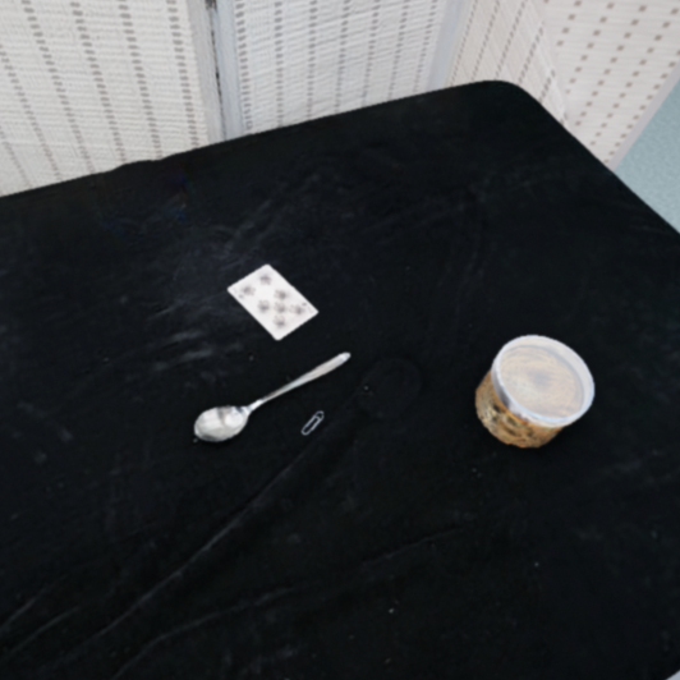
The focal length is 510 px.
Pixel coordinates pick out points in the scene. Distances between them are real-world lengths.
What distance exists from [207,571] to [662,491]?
15.83 inches

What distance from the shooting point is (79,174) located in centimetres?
92.0

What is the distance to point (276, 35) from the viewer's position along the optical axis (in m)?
0.772

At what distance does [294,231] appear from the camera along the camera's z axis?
1.949ft

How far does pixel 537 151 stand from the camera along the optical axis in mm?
716

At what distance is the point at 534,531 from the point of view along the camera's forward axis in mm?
428

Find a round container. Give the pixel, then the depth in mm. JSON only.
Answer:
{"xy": [528, 373], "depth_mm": 442}

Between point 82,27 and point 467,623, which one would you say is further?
point 82,27

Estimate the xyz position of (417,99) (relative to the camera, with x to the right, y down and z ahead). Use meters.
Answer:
(0.111, -0.348, 0.747)

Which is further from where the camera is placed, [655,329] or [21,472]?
[655,329]

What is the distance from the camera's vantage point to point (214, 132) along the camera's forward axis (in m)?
0.830

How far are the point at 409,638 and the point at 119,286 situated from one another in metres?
0.428

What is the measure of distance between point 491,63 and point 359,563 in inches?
41.32

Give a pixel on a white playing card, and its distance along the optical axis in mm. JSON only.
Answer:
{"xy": [274, 299], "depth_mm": 535}

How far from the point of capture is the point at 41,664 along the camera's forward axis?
0.345m

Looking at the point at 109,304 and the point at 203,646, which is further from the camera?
the point at 109,304

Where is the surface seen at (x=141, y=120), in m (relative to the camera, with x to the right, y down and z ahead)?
(-0.323, -0.355, 0.823)

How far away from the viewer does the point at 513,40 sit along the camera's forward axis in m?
1.035

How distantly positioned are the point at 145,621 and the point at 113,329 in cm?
27.1

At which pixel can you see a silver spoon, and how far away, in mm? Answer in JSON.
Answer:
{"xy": [211, 425], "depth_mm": 448}
